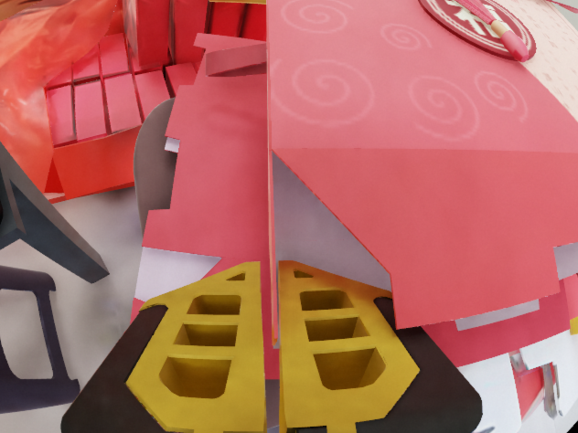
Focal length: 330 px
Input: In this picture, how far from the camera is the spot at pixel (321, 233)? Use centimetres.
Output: 11.8 centimetres.
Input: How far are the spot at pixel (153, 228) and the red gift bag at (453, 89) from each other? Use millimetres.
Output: 132 millimetres.
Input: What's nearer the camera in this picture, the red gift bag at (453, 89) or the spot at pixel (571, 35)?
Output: The red gift bag at (453, 89).
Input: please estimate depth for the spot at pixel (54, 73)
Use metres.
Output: 0.440 metres.
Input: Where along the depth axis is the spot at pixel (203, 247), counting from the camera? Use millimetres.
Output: 145 millimetres.
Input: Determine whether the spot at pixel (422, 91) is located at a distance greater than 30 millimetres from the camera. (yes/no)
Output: Yes.
